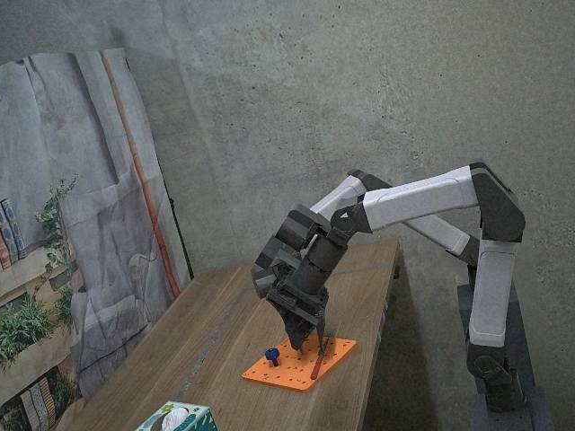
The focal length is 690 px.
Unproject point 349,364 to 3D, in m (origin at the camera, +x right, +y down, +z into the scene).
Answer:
(0.140, 0.338, 1.567)

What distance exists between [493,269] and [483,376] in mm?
194

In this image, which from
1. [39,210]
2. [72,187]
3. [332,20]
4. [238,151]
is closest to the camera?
[39,210]

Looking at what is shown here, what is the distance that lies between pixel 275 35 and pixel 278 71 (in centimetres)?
10.9

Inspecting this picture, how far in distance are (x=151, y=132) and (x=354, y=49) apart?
73.7 centimetres

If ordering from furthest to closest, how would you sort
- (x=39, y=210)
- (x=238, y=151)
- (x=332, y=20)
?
(x=238, y=151), (x=332, y=20), (x=39, y=210)

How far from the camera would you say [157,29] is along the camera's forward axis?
219.5 centimetres

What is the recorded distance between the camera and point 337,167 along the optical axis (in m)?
2.220

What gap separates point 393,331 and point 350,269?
0.411m

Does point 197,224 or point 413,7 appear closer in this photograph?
point 413,7

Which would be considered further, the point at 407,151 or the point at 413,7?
the point at 407,151

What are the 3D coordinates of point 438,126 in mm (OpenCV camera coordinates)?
(461, -272, 2101)

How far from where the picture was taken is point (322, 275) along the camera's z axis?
120.2 cm

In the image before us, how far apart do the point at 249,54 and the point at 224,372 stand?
39.35 inches

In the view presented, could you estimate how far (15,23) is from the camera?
7.542 ft

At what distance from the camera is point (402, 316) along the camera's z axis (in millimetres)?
2355

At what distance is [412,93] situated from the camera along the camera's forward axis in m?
2.084

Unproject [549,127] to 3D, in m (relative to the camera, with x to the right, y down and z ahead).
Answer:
(0.772, -0.258, 2.029)

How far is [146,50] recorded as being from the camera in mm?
2228

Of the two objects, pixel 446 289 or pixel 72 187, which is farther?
pixel 446 289

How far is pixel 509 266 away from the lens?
1132 mm

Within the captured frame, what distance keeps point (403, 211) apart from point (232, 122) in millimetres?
1208

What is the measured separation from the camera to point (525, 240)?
7.101ft
